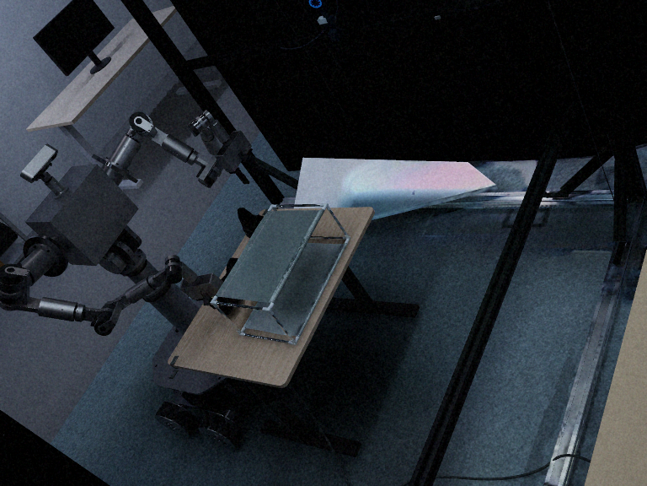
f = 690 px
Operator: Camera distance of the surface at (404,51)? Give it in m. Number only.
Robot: 3.14
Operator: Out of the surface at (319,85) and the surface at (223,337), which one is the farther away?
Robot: surface at (319,85)
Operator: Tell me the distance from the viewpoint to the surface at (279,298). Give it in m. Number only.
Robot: 2.54
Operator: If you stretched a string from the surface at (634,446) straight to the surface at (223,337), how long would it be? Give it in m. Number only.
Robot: 1.58
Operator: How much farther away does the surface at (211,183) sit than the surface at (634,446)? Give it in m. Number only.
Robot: 1.45
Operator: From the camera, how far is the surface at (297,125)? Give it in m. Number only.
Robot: 3.91
